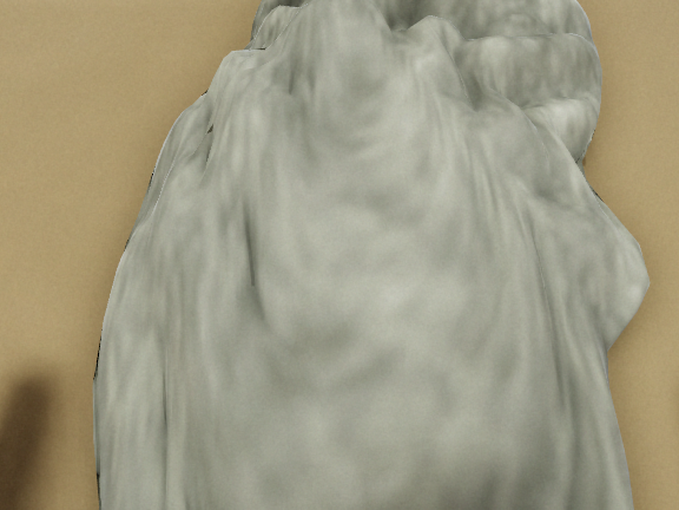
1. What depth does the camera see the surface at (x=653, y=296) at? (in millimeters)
107 mm
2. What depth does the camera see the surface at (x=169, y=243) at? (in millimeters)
89 mm
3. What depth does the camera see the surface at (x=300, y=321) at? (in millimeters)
84 mm
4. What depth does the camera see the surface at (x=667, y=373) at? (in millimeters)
100 mm
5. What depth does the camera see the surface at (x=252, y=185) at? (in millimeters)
94 mm
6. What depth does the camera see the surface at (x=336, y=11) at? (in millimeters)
110 mm
